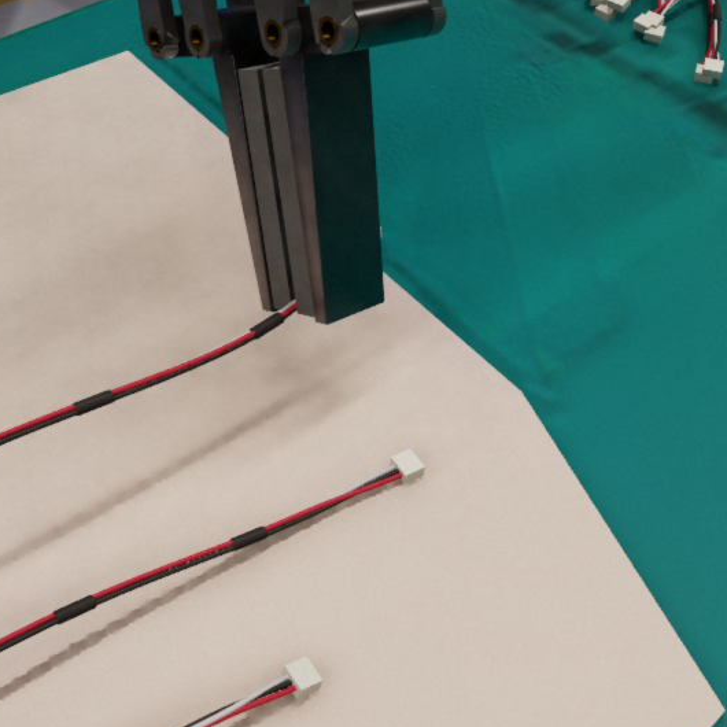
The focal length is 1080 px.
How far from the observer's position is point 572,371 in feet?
1.026

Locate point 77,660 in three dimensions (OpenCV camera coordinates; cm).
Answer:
(-6.5, 6.8, 24.6)

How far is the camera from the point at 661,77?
1.364 feet

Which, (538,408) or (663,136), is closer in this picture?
(538,408)

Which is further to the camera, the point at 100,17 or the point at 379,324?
the point at 100,17

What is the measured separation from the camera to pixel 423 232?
35.2 cm

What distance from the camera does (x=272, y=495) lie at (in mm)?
278

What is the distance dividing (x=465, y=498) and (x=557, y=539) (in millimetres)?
26

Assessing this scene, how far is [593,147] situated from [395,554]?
18.7 centimetres

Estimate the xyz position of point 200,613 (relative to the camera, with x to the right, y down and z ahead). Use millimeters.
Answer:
(-38, 59, 255)

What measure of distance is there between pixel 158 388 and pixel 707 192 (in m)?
0.199

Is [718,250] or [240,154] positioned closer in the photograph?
[240,154]

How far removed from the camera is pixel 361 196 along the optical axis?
265 millimetres

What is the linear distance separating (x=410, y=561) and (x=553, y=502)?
42 mm

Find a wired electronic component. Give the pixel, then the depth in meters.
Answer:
(401, 461), 0.281 meters

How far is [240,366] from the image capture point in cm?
30.7

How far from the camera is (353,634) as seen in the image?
0.252 m

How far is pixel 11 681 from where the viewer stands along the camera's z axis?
9.55 inches
